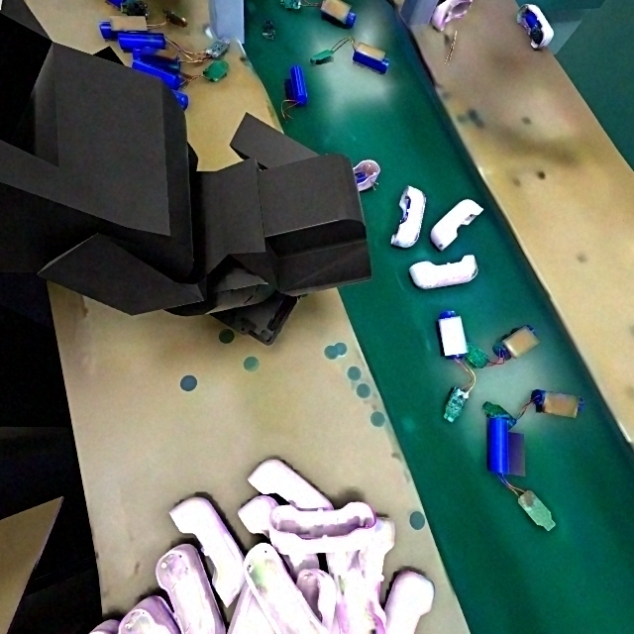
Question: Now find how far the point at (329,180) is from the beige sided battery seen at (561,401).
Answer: 16.7 inches

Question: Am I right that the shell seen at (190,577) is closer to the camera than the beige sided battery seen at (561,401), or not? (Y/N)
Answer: Y

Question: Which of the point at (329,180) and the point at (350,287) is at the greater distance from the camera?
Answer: the point at (350,287)

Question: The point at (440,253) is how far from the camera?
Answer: 18.8 inches

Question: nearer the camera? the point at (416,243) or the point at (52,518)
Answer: the point at (52,518)

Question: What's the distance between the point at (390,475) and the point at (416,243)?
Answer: 11.8 inches

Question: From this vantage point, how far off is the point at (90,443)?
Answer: 12.9 inches

